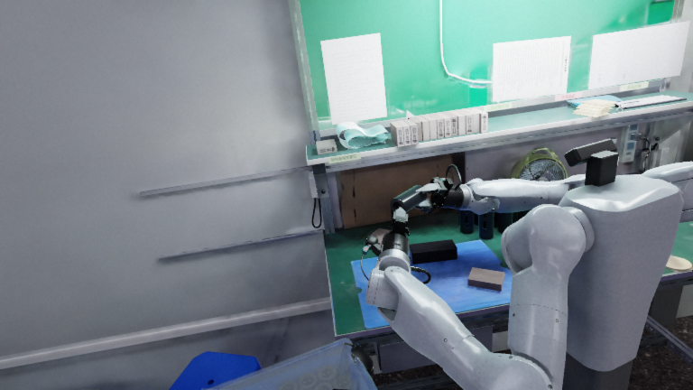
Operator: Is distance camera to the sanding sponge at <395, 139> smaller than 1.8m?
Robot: yes
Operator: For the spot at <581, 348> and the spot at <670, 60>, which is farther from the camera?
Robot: the spot at <670, 60>
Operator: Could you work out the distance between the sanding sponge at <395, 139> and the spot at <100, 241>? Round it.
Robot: around 1.3m
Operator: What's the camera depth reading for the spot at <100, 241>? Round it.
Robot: around 1.6m
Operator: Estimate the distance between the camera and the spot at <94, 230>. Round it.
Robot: around 1.6m
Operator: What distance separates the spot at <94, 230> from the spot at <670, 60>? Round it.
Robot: around 2.4m
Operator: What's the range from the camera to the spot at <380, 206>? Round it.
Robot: around 1.7m
